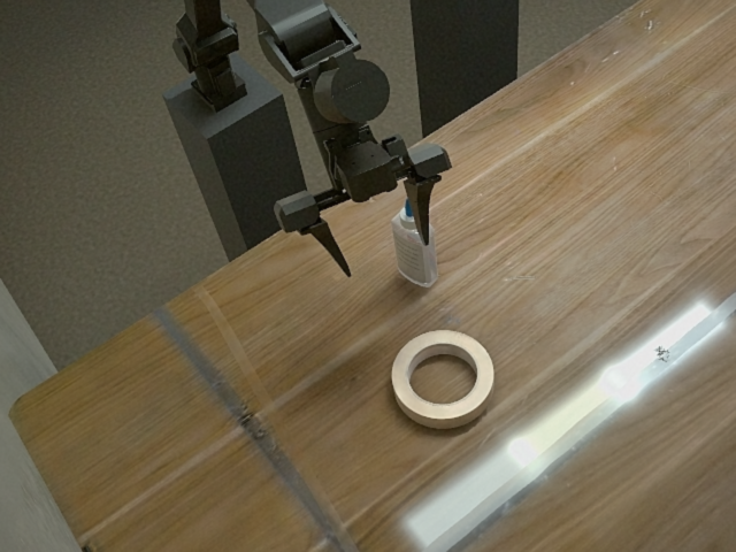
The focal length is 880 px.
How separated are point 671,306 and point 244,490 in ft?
1.79

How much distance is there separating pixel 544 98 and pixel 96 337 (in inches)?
54.29

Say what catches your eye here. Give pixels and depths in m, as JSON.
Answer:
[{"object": "glue bottle", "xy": [419, 271], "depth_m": 1.093}]

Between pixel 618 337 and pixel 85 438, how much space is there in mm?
640

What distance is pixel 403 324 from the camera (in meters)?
1.09

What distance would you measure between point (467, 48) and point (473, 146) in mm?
403

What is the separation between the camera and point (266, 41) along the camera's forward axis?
0.86m

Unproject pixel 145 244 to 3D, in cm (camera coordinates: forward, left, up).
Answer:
(237.6, 59.9, 8.5)

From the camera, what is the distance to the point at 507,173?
121.4cm

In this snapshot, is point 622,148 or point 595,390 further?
point 622,148

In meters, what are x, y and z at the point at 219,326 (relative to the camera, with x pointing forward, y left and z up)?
(1.118, 0.189, -0.063)

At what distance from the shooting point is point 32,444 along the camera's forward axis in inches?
41.26

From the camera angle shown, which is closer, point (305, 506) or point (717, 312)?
point (305, 506)

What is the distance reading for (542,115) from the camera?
50.03 inches

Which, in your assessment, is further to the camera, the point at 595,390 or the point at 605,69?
the point at 605,69

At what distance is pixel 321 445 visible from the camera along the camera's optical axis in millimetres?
1003

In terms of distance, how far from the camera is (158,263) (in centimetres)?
233.0

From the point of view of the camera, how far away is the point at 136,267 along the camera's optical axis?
7.651 ft
